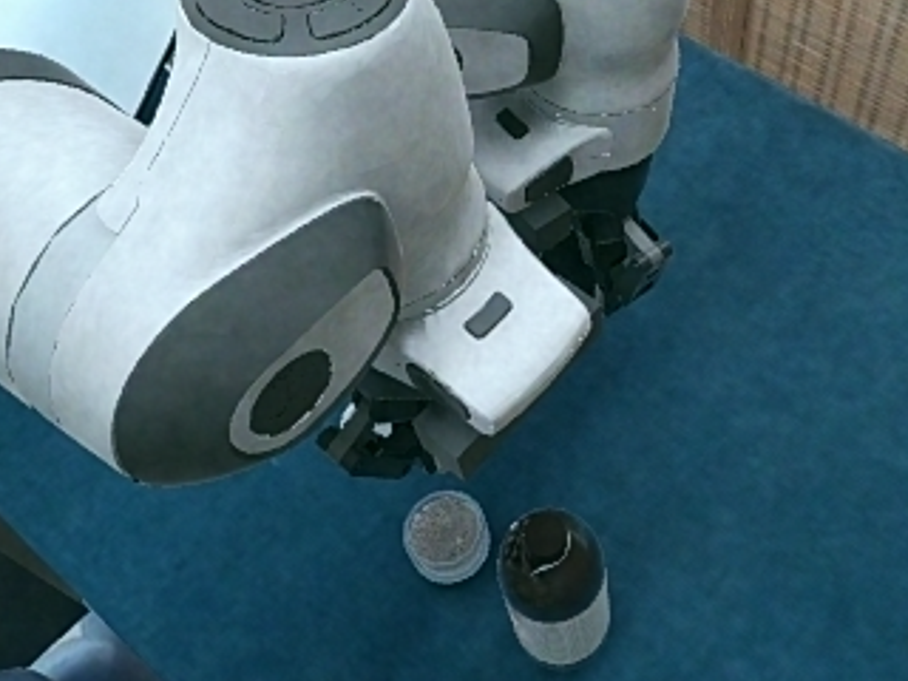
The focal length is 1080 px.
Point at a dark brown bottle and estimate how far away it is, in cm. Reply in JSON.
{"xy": [534, 585], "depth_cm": 60.6}
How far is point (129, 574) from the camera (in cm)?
78.5
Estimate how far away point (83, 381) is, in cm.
30.7
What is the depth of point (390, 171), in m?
0.350
